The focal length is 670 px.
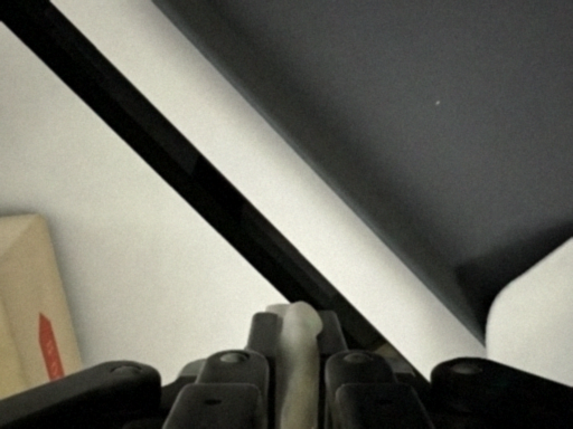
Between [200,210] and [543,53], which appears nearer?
[543,53]

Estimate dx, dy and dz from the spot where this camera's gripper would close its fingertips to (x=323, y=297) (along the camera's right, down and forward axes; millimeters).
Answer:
(60, 103, 935)

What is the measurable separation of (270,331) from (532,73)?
0.579 feet

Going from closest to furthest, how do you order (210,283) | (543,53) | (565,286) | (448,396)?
(448,396)
(543,53)
(565,286)
(210,283)

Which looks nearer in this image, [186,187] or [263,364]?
[263,364]

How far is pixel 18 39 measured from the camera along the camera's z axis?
10.69 inches

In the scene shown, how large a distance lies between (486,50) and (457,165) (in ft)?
0.158

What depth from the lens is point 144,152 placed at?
0.969 feet

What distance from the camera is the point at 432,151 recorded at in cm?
27.9

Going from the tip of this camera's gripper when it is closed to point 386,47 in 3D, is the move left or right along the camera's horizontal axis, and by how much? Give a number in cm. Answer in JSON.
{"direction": "right", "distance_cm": 3.8}

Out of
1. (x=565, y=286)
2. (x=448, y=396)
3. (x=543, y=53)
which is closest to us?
(x=448, y=396)

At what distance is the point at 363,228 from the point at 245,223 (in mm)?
762

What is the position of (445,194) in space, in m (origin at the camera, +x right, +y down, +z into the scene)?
(0.068, -0.008, 0.287)

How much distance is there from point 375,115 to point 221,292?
0.111 m

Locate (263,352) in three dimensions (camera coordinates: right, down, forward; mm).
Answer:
(-5, 28, 135)

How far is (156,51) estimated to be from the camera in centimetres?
26.5

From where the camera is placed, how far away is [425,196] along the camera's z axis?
287mm

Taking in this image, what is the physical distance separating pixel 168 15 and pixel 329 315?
5.10 inches

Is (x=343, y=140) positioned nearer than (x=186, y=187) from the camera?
Yes

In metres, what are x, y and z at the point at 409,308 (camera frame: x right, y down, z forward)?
(0.057, 0.044, 0.312)

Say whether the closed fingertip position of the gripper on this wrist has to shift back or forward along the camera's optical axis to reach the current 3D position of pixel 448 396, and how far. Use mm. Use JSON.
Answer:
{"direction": "back", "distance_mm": 56}

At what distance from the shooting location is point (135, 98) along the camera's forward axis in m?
0.946

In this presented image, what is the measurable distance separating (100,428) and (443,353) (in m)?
0.235

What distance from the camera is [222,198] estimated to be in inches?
30.63

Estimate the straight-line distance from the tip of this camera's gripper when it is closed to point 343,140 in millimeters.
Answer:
128

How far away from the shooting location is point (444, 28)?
0.854ft

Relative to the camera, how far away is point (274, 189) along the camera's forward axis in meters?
0.288
